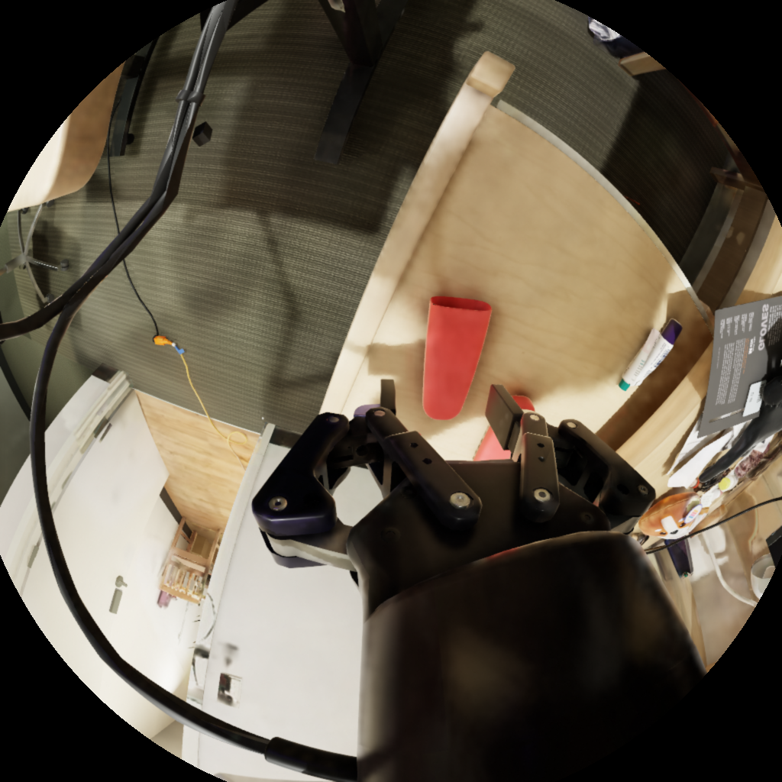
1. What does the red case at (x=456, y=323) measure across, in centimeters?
Somewhere near 4.0 centimeters.
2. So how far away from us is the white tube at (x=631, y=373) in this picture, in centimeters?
Looks like 21.3 centimeters.
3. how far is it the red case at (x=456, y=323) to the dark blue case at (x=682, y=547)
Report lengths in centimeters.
Roughly 79.1 centimeters in a straight line.
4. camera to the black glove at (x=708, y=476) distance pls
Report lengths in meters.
The depth is 0.176 meters.
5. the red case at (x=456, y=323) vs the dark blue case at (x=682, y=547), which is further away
Looks like the dark blue case.
